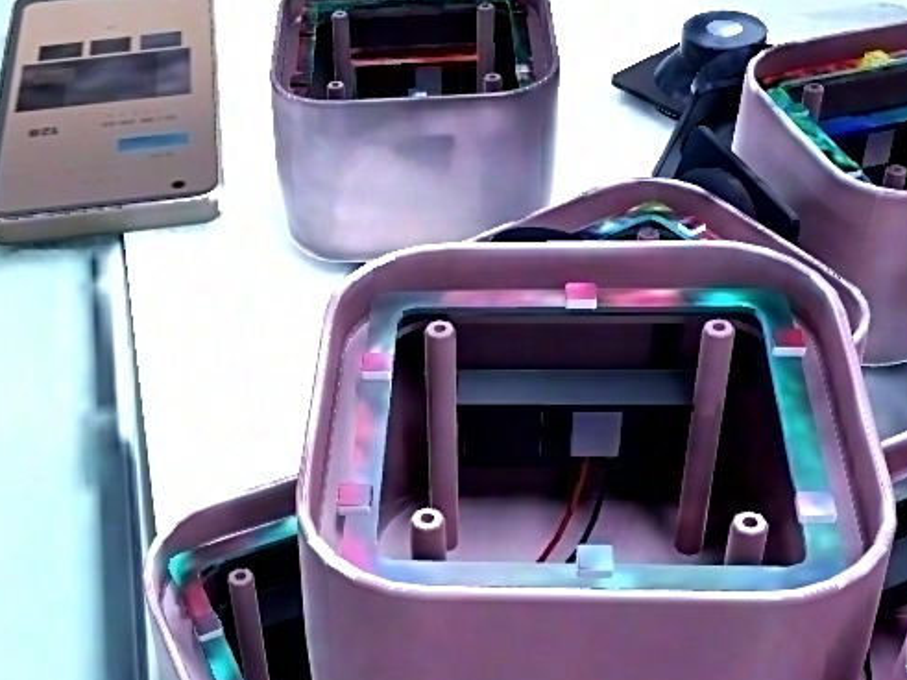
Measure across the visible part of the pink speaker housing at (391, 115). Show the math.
True span ~ 8.1 cm
Endpoints: (273, 122), (559, 106)
Span in pixels = sqrt((559 - 273)**2 + (122 - 106)**2) = 286 px
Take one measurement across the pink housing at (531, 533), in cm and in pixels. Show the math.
True span ~ 8.2 cm
Endpoints: (297, 533), (893, 533)
Span in pixels = 893 - 297 = 596 px
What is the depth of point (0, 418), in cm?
40.8
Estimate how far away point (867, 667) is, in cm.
30.7
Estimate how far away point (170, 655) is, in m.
0.264
